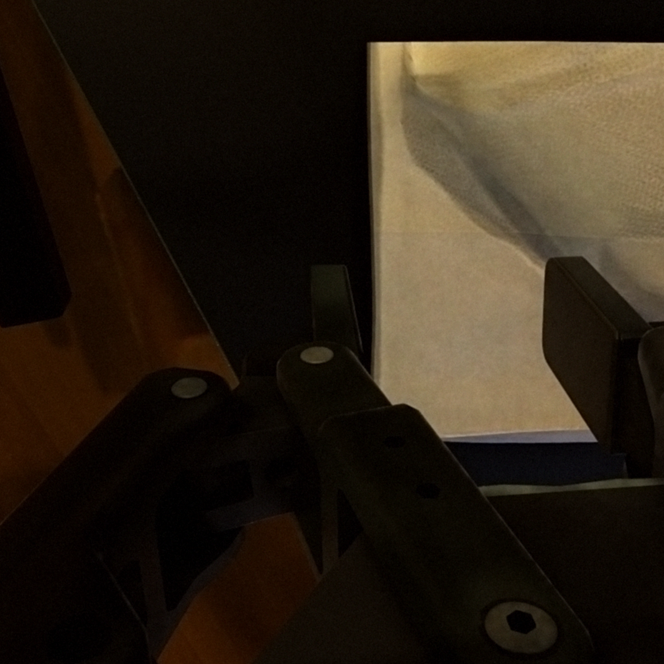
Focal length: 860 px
1. Given 90 centimetres, is point (222, 655) nearer the camera than that?
No
2. Given 200 centimetres, is point (14, 105) nearer the camera than that?
Yes
3. Given 10 centimetres, is point (140, 44) nearer the camera than that?
No
